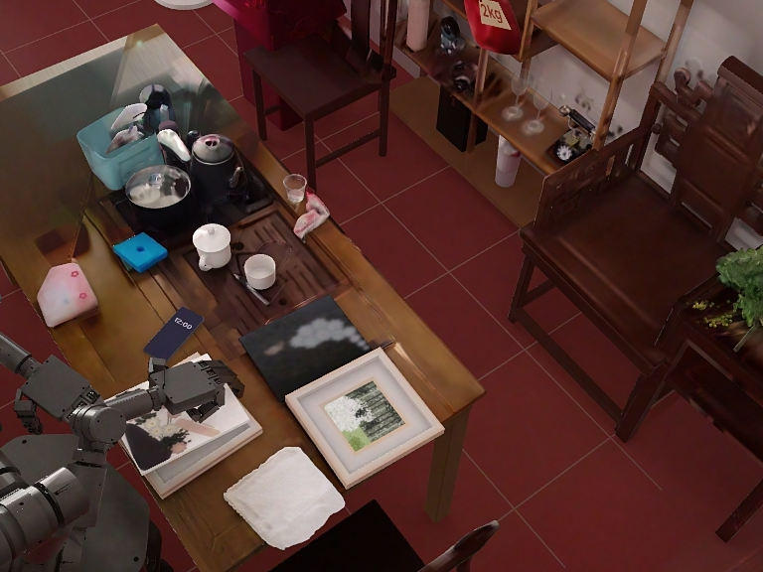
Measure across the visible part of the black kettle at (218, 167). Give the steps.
Physical size ≈ 14.1 cm
Edges: (189, 170), (243, 165)
Apparent size = √((243 - 189)² + (170 - 165)²) = 54 px
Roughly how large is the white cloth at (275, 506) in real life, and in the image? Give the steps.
Physical size ≈ 18.7 cm
Edges: (252, 527), (318, 469)
Apparent size = √((318 - 252)² + (527 - 469)²) = 88 px
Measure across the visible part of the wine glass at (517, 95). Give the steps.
Physical size ≈ 17.6 cm
Edges: (514, 118), (522, 68)
Apparent size = √((522 - 514)² + (118 - 68)²) = 51 px
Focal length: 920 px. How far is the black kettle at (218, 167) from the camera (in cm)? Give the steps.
Depth = focal length × physical size / apparent size = 920 × 14.1 / 54 = 240.2 cm
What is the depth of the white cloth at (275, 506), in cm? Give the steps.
Depth = focal length × physical size / apparent size = 920 × 18.7 / 88 = 195.5 cm
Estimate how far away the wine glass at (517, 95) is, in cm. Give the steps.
Depth = focal length × physical size / apparent size = 920 × 17.6 / 51 = 317.5 cm
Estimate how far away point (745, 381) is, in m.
2.28
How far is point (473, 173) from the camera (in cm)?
342.3
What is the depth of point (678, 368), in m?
2.57
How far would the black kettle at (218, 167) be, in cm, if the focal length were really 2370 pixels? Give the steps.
Depth = focal length × physical size / apparent size = 2370 × 14.1 / 54 = 618.8 cm
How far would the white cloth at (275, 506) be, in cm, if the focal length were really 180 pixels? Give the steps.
Depth = focal length × physical size / apparent size = 180 × 18.7 / 88 = 38.2 cm
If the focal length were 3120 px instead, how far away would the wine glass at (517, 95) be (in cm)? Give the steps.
Depth = focal length × physical size / apparent size = 3120 × 17.6 / 51 = 1076.7 cm
